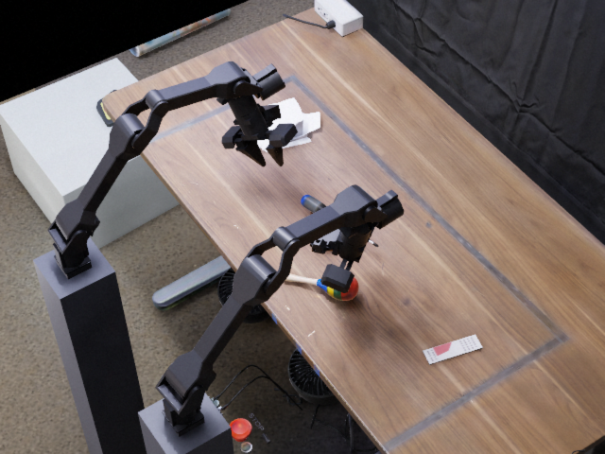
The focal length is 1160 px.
| the flat white rectangular strip at pixel (x=451, y=352) camera range | 2.5 meters. |
| camera depth of the surface at (x=91, y=390) | 2.9 meters. |
| camera-to-white box at pixel (x=340, y=12) distance | 3.2 meters. |
| camera range to the surface at (x=438, y=25) | 3.1 meters. |
| d(the flat white rectangular strip at pixel (x=451, y=352), the white box at pixel (x=340, y=12)) | 1.1 meters. |
| sensor-to-surface at (x=122, y=387) distance | 3.0 meters. |
